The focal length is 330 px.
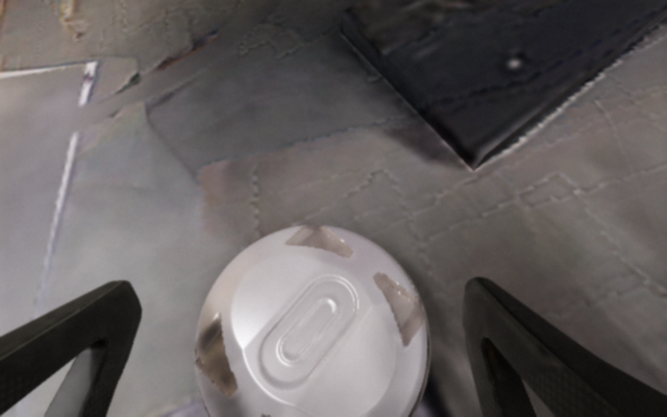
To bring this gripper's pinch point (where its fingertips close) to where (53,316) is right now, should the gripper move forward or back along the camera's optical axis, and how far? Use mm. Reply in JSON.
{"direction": "back", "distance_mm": 22}

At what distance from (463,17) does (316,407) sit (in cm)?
23.5

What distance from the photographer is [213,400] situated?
0.320 ft

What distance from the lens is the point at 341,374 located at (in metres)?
0.096

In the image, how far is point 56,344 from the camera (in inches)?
2.61

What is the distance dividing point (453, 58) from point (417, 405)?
183 mm

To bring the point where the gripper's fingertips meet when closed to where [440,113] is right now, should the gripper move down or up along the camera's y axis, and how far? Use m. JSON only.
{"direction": "up", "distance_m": 0.076}

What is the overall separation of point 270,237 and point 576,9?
25.1 cm

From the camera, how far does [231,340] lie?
10.0 cm

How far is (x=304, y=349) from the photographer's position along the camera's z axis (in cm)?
9.8

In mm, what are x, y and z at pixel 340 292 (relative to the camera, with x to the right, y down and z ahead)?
(2, 27, 106)

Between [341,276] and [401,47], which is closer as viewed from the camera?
[341,276]

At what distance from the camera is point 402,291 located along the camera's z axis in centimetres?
11.3

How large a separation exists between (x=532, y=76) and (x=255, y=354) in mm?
205

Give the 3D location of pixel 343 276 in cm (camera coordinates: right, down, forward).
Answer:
(0.3, 2.2, 10.7)

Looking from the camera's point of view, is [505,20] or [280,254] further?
[505,20]

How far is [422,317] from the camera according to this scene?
11.1 cm

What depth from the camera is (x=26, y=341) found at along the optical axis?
61mm

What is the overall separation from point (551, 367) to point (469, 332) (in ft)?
0.109

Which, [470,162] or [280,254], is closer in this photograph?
[280,254]

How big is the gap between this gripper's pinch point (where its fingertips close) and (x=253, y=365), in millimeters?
26

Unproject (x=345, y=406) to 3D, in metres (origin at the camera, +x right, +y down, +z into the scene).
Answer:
(0.003, 0.056, 0.093)

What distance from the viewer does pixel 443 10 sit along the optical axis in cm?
21.6

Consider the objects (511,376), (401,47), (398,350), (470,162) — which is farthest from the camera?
(401,47)

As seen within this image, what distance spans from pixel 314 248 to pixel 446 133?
4.45 inches

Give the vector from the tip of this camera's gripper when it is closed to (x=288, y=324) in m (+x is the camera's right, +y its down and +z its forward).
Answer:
(-0.005, 0.012, 0.009)

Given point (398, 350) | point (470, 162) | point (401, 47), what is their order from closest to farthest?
point (398, 350) < point (470, 162) < point (401, 47)
